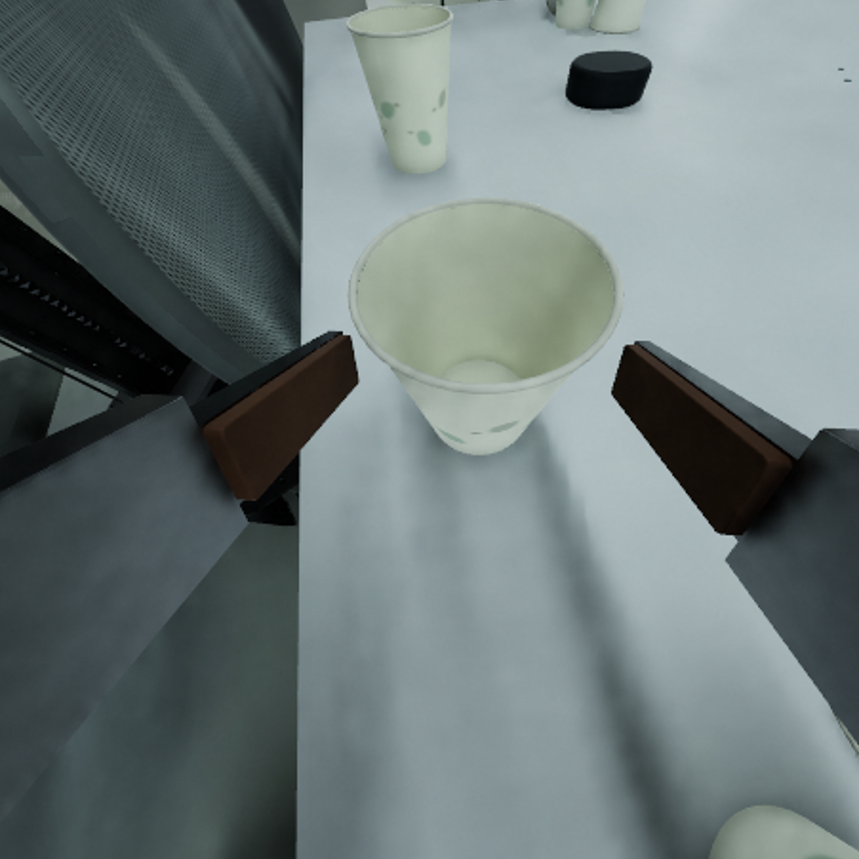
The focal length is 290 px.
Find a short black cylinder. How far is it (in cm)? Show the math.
Pixel: (595, 71)
Edges: (568, 79), (649, 79)
Span in the image = 649 - 568 = 81 px
Real span ≈ 8.0 cm
Distance = focal length * real span / span in the image = 290 * 8.0 / 81 = 28.6 cm
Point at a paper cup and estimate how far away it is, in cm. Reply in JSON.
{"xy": [524, 288], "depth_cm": 11.8}
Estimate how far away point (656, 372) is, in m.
0.063
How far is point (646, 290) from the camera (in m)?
0.190
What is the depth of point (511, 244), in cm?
10.7
